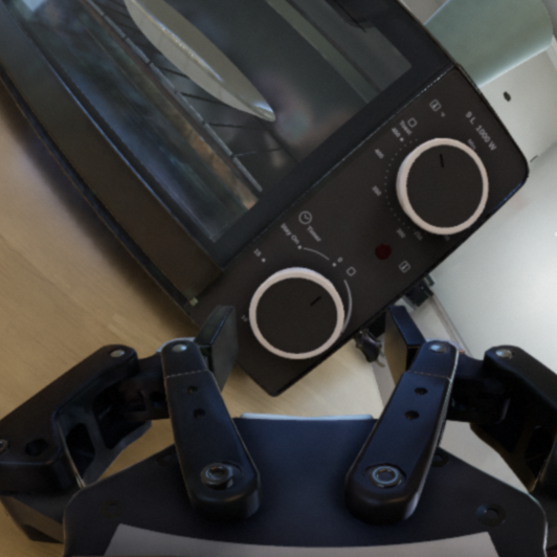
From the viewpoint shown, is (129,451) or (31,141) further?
(31,141)

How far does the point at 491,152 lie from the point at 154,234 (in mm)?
173

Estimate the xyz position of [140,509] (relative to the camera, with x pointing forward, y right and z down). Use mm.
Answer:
(52, -24, 39)

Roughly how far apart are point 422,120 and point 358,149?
35mm

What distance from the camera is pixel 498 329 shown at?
1369mm

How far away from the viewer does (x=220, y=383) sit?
0.406 ft

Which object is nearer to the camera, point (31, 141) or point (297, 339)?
point (297, 339)

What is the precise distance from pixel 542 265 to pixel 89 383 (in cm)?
174.4

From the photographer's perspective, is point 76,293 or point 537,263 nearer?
point 76,293

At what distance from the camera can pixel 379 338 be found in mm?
1921

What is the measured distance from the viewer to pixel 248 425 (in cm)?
7.6

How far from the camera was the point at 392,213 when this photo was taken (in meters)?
0.171

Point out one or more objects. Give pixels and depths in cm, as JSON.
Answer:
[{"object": "black toaster oven", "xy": [308, 87], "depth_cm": 15.7}]

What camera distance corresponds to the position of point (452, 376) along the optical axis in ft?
0.279

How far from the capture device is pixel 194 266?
0.182 m

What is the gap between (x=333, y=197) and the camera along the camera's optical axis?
17.1 cm

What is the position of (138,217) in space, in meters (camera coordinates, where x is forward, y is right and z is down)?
(0.178, -0.070, -0.029)

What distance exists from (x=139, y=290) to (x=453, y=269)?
1.879m
